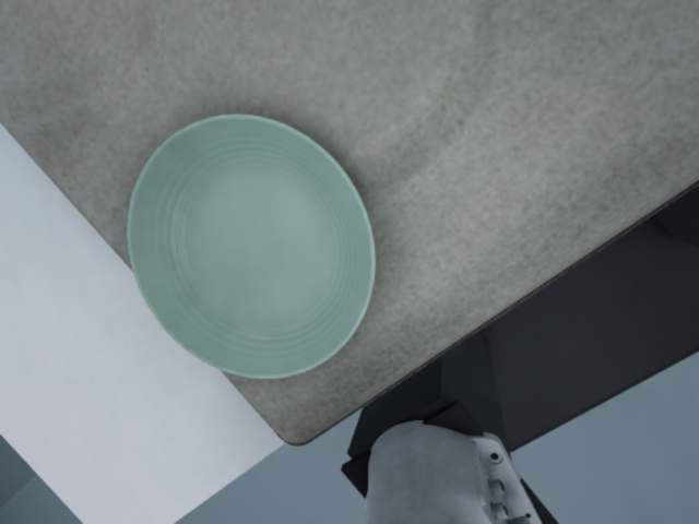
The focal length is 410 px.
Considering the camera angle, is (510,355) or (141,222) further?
(510,355)

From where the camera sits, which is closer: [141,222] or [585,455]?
[141,222]

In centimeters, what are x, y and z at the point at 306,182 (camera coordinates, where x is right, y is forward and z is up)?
(-3.1, 29.9, 5.8)

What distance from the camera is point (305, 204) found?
0.30 m

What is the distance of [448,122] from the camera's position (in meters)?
0.27

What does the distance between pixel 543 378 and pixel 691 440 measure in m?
0.61

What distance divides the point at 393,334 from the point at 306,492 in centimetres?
131.6

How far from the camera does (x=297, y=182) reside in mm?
301

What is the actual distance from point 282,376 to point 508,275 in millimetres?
182

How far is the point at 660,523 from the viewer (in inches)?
44.77

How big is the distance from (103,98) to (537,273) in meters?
0.36

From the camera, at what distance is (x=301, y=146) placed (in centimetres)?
27.4

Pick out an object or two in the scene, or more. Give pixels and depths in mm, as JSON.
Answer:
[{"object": "plate", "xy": [276, 217], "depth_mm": 313}]

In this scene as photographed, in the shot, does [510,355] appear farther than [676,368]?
No

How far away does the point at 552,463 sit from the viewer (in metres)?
1.17

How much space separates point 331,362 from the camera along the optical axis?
1.115ft

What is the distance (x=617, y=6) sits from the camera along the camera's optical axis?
0.779ft

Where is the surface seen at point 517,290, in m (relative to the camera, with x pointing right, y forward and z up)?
(0.122, 0.299, -0.021)
